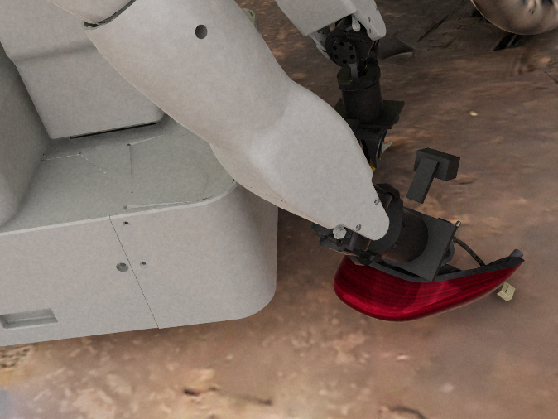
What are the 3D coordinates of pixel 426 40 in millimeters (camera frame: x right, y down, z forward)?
(294, -338, 1534)

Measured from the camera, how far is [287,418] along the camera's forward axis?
89.0cm

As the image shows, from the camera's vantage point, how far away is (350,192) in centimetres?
68.7

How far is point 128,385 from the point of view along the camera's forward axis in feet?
3.214

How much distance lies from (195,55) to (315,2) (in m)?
0.474

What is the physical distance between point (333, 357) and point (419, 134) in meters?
0.489

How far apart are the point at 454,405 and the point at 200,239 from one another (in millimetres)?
346

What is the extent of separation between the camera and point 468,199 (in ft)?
3.714

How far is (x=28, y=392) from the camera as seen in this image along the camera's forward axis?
3.299 ft

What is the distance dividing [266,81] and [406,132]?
72.8 centimetres

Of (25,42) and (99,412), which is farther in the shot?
(99,412)

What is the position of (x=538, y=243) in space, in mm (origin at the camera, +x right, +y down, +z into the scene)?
(350, 47, 1032)

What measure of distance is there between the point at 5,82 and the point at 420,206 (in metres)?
0.613

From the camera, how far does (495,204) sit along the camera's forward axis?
111.2 centimetres

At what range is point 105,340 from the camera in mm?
1052

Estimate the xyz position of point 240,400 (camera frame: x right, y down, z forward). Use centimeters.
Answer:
(-4.8, 23.8, 92.5)

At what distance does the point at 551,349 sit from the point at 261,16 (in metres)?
1.145

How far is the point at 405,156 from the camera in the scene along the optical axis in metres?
1.246

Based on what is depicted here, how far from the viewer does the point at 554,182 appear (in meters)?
1.123

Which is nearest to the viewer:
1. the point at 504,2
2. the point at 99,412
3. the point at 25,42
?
the point at 25,42

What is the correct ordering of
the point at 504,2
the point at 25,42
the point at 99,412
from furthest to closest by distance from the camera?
the point at 504,2, the point at 99,412, the point at 25,42

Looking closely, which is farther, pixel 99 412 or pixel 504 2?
pixel 504 2
